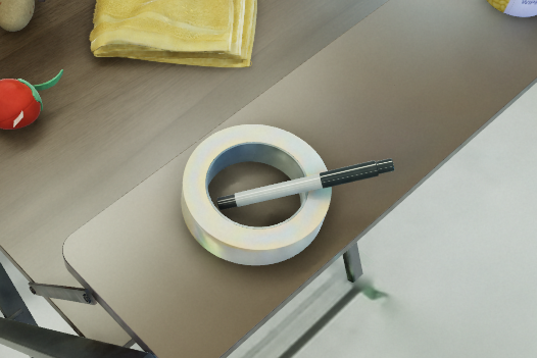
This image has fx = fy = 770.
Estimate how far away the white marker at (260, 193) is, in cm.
56.7
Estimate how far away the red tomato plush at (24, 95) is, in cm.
73.7
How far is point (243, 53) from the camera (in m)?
0.84
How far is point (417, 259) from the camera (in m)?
1.53
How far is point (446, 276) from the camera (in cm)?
151.2
